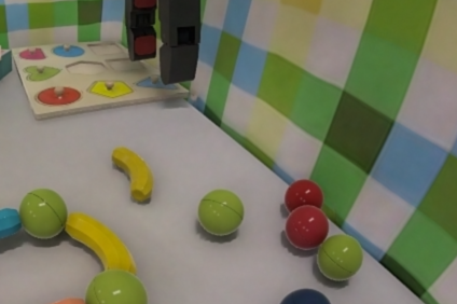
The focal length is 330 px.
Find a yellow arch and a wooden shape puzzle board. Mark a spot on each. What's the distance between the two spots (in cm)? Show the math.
Yellow arch: at (91, 237), depth: about 20.2 cm
Wooden shape puzzle board: at (111, 64), depth: about 53.6 cm
Gap across the image: about 21.7 cm
Depth gap = 53.6 - 20.2 = 33.4 cm
Distance = sqrt(gap across the image^2 + depth gap^2) = sqrt(21.7^2 + 33.4^2) = 39.8 cm
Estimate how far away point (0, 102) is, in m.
0.367
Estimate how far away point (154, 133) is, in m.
0.367
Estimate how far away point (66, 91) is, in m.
0.405
